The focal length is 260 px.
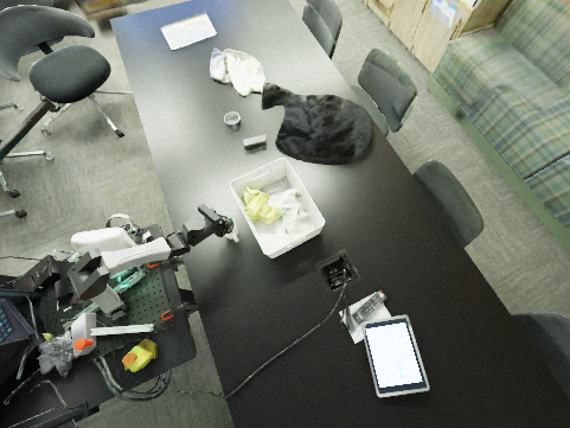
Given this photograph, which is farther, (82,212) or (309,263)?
(82,212)

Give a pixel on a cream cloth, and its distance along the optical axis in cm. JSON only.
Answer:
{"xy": [243, 65], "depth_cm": 158.9}

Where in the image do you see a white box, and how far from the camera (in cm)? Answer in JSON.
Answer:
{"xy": [275, 178], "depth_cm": 132.0}

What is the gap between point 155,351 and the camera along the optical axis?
3.431ft

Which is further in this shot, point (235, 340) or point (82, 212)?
point (82, 212)

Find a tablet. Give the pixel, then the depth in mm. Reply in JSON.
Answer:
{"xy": [384, 338], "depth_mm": 1008}

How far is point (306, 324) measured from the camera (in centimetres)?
109.7

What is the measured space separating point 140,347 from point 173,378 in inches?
34.97

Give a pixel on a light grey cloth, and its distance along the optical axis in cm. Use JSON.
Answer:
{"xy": [299, 224], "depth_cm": 119.4}

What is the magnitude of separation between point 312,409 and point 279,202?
875mm

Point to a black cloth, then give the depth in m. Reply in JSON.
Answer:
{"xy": [318, 141], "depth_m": 1.369}

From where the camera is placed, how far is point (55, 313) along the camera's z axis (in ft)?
3.671

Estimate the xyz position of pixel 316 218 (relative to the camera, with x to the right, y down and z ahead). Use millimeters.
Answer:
(154, 21, 1169)

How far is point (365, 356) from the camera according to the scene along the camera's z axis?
3.406 feet

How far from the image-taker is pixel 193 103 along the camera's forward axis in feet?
5.127

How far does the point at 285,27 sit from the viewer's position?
178.0 centimetres

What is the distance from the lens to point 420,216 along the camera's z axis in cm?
123.7

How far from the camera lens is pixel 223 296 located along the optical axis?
115.9 centimetres

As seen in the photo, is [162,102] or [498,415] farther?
[162,102]

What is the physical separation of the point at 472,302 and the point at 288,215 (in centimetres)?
91.5

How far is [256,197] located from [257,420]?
87.0cm

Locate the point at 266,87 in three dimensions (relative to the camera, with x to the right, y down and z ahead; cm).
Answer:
(-9.8, -72.5, 147.4)
